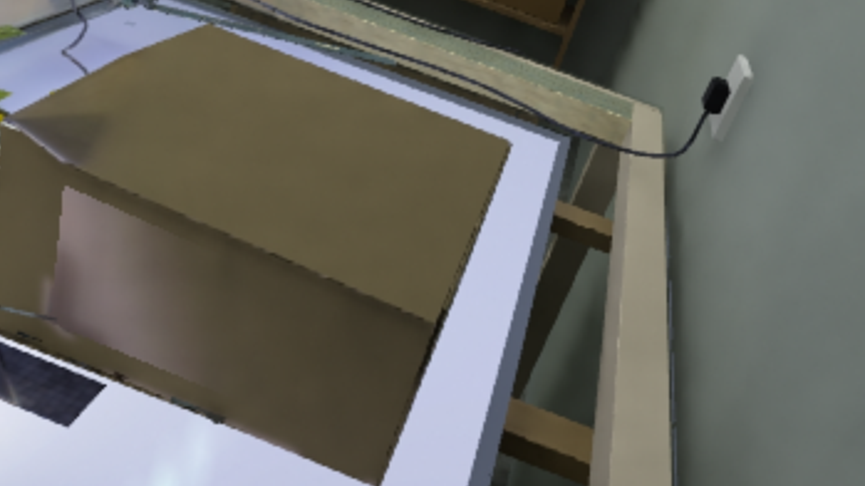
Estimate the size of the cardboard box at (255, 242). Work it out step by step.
Physical size ≈ 28.6 cm
Endpoints: (0, 143), (445, 317)
Size in the image = √((445 - 0)² + (317 - 143)²) = 478 px
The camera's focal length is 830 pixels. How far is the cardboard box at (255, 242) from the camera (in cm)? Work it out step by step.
Distance = focal length · physical size / size in the image = 830 · 28.6 / 478 = 49.7 cm
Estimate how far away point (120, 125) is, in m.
0.524
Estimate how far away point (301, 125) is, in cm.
59.8
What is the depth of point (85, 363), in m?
0.555
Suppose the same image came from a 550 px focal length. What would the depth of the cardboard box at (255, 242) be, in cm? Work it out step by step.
Distance = focal length · physical size / size in the image = 550 · 28.6 / 478 = 32.9 cm
